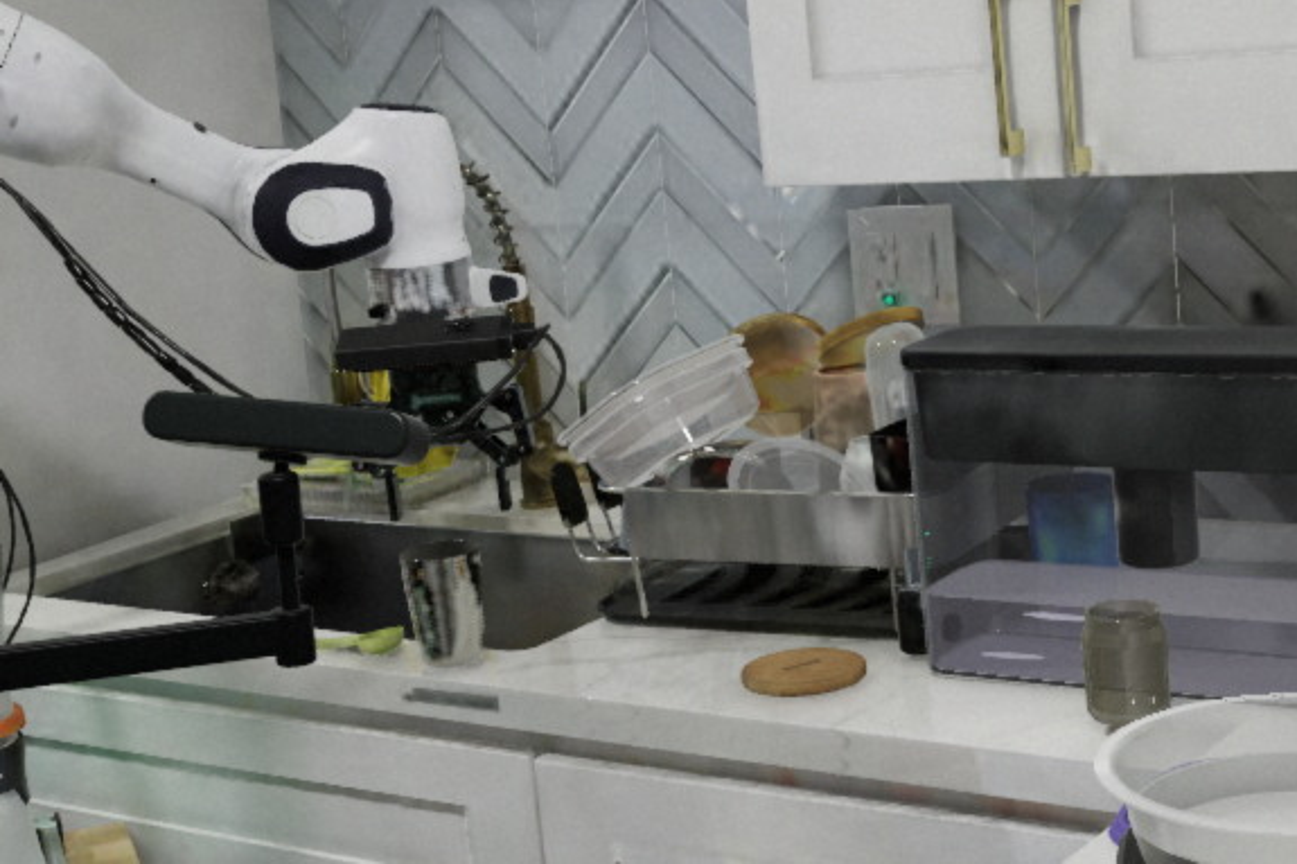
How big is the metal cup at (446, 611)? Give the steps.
Real span ≈ 11.4 cm
Edge pixels: (438, 541), (453, 667)
Span in pixels = sqrt((453 - 438)^2 + (667 - 541)^2) = 127 px
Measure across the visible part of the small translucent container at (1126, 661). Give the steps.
Real span ≈ 6.0 cm
Edge pixels: (1083, 664), (1168, 660)
Span in pixels = sqrt((1168 - 1083)^2 + (664 - 660)^2) = 85 px
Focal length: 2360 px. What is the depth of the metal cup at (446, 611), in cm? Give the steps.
Depth = focal length * real span / span in pixels = 2360 * 11.4 / 127 = 211.8 cm
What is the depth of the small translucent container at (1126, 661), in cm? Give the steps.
Depth = focal length * real span / span in pixels = 2360 * 6.0 / 85 = 166.6 cm
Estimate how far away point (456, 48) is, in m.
2.662
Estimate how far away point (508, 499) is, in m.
1.973
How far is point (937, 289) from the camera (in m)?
2.351
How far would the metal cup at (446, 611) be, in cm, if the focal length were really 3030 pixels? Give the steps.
Depth = focal length * real span / span in pixels = 3030 * 11.4 / 127 = 272.0 cm
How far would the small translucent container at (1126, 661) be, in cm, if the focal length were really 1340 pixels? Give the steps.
Depth = focal length * real span / span in pixels = 1340 * 6.0 / 85 = 94.6 cm
